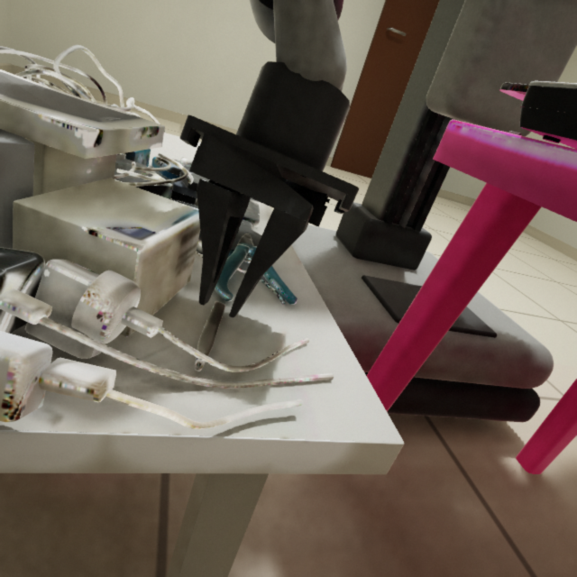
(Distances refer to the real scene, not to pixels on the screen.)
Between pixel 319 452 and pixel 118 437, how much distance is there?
97 mm

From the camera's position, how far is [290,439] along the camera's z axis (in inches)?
7.92

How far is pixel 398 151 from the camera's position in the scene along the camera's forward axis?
0.79 m

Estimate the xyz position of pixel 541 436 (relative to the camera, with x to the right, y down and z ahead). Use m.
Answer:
(0.416, 0.244, 0.677)

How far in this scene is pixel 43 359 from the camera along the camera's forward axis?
0.501 feet

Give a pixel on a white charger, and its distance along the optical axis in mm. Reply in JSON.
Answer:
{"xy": [25, 370], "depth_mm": 144}

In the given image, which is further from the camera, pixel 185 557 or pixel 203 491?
pixel 185 557

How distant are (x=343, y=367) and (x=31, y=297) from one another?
18.0 cm

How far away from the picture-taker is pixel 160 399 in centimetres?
19.9

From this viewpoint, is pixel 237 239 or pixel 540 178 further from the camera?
pixel 237 239

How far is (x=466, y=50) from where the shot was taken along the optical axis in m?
0.59

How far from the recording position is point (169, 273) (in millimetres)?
258

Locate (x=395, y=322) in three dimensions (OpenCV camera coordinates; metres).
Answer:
(0.163, 0.051, 0.627)

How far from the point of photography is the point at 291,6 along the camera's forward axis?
0.21 metres

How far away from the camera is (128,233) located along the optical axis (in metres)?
0.22

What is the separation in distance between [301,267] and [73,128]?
23.4 cm

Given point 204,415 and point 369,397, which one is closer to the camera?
point 204,415

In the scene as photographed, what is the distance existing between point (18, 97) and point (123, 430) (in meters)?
0.20
